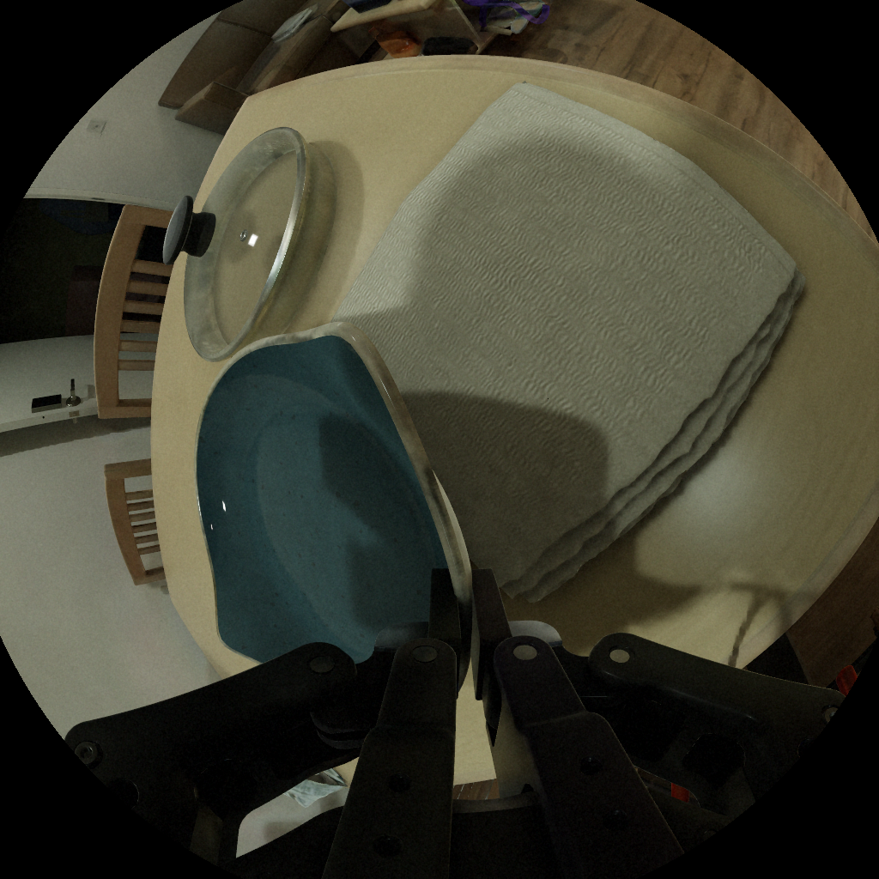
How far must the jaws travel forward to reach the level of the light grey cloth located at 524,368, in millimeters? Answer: ~37 mm.
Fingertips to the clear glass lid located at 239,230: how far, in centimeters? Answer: ~24.2 cm.
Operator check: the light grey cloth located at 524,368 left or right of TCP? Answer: Right.
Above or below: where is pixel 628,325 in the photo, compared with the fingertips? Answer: Above.
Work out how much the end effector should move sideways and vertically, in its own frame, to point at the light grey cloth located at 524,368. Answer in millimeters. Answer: Right 27 mm / up 75 mm.
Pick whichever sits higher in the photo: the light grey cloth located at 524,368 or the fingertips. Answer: The light grey cloth located at 524,368.
